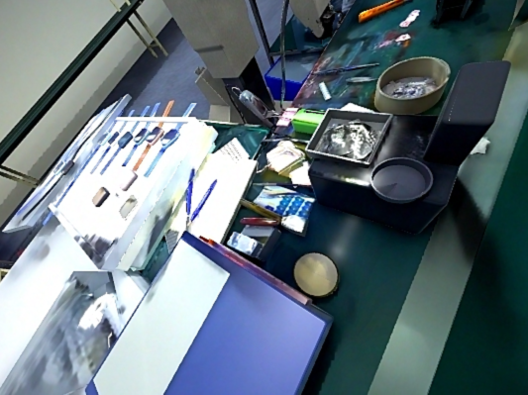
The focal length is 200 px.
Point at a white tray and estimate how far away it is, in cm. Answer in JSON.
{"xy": [114, 234], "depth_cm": 39.0}
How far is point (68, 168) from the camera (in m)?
0.602
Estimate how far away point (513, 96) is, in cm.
26.9
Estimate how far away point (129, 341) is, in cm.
26.5
